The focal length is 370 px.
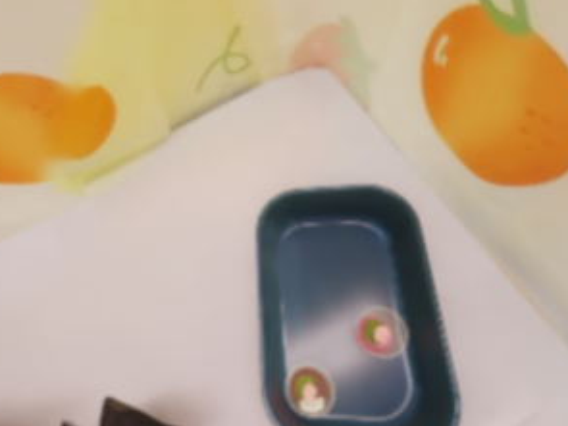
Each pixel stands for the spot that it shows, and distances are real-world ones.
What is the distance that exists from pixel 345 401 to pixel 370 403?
2.4 centimetres

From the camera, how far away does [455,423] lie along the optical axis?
0.338 metres

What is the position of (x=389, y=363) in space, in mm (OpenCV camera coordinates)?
(102, 155, 411)

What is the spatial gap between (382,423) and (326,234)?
0.195 m

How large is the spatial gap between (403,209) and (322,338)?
6.33 inches

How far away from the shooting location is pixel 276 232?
459mm

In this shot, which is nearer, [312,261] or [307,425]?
[307,425]

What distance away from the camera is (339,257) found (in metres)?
0.453

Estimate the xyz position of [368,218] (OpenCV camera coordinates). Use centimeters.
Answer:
(9.4, 1.0, 46.6)

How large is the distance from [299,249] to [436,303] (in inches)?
5.90

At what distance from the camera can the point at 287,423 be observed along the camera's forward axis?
35.4cm

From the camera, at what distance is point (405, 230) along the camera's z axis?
1.394 ft

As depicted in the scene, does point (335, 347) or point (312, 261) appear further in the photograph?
point (312, 261)

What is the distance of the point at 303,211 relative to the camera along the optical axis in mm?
455

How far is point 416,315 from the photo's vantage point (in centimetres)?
40.5

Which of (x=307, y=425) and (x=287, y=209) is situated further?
(x=287, y=209)

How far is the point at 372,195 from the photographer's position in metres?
0.430
